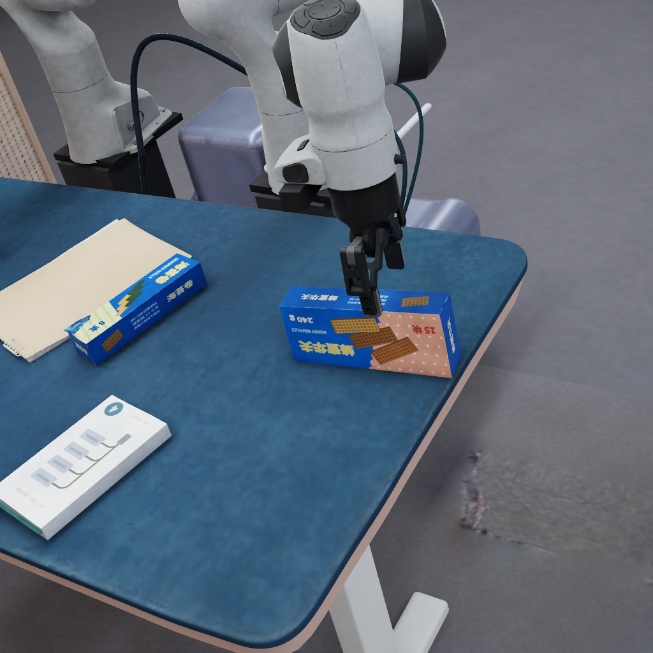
**Question:** i need the depth for the white box @ (81,458)
Tell me briefly.
**Answer:** Approximately 1.15 meters.

**Question:** What is the depth value of the slim blue cookie box @ (143,300)? Answer in a sentence.
**Answer:** It's 1.35 meters away.

**Question:** What is the depth value of point (489,318)? Tell me briefly.
**Answer:** Close to 1.23 meters.

**Question:** From where the camera sits, does point (231,27) lie nearer than point (124,493)?
**Answer:** No.

**Question:** What's the depth of point (71,199) in this frame? Tell me briefly.
**Answer:** Around 1.74 meters.

**Question:** Is point (7,357) in front of point (64,521), as seen from the camera?
**Answer:** No.

**Question:** Say the depth of point (379,170). Tell me briefly.
**Answer:** Roughly 0.98 meters from the viewpoint.

**Question:** Between the white box @ (81,458) and the slim blue cookie box @ (143,300), what's the distance? Tell me briefly.
**Answer:** Straight line: 0.29 meters.

